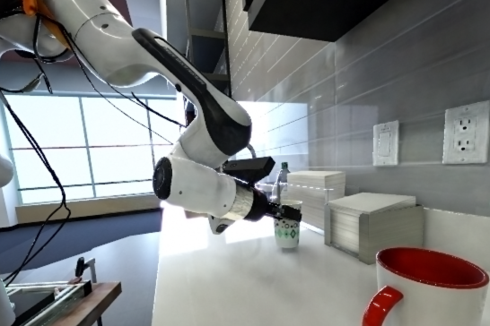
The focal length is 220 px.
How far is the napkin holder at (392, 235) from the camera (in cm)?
48.4
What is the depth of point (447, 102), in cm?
45.0
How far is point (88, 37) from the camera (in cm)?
35.0
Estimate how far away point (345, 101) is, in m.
0.698
